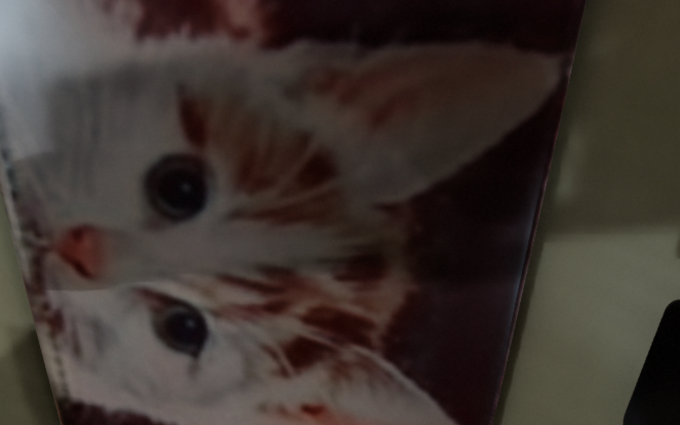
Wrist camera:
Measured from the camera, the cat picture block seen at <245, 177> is 8.0cm away.
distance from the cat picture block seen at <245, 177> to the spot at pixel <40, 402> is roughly 6.5cm
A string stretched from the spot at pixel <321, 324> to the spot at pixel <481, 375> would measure 2.8cm.
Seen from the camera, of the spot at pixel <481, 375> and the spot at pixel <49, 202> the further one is the spot at pixel <481, 375>.
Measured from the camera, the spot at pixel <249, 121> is 7.6cm away.
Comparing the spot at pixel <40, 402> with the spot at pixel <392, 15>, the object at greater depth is the spot at pixel <40, 402>.
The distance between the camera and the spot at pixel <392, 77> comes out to 7.5cm.
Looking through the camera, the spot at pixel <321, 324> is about 9.4cm away.
